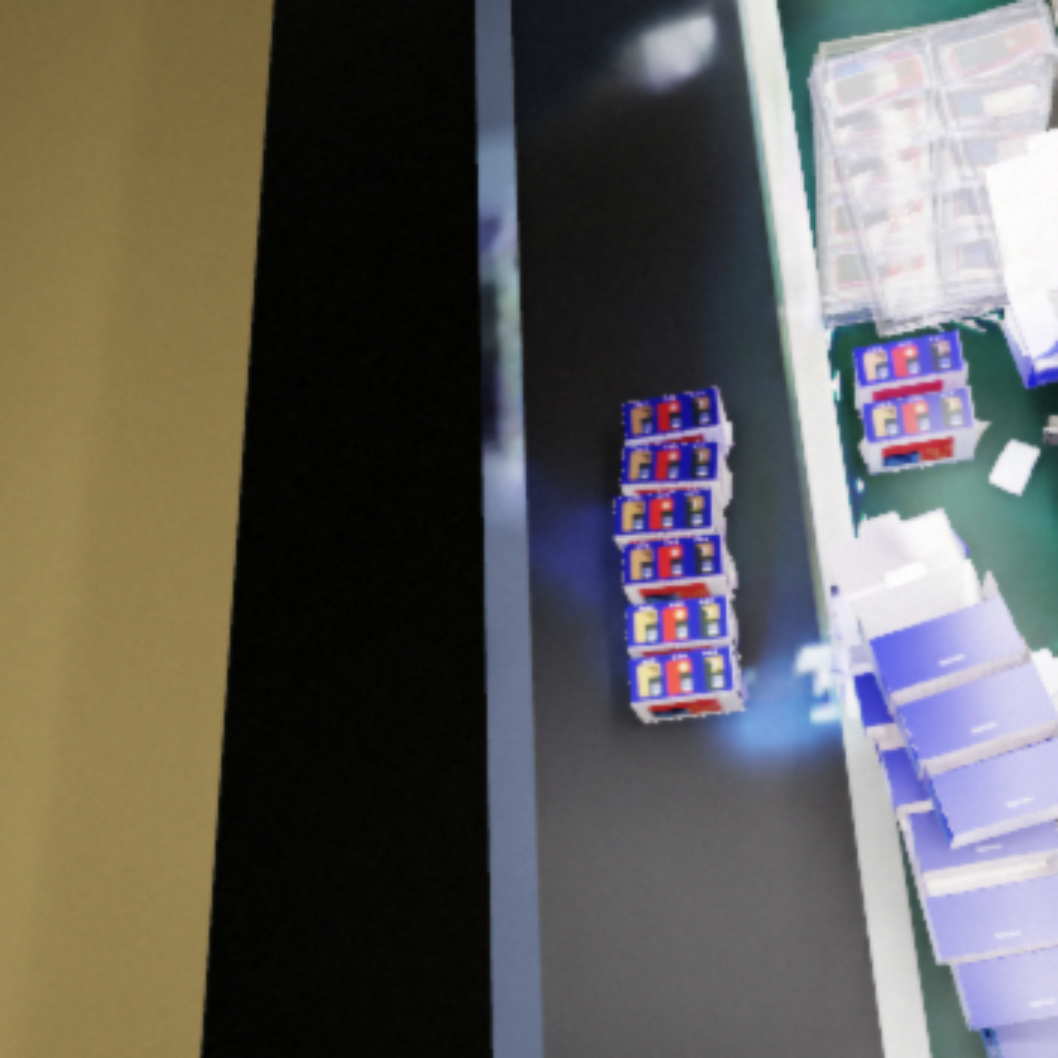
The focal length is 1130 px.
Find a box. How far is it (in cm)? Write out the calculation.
Pixel: (661, 688)
Endpoints: (631, 690), (747, 677)
Size in pixels = √((747 − 631)² + (690 − 677)²) = 117 px
Real size ≈ 14.4 cm
Depth = focal length × real size / size in pixels = 1130 × 14.4 / 117 = 139.1 cm
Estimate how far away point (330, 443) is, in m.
1.661
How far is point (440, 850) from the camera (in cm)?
140.3
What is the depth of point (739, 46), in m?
1.709
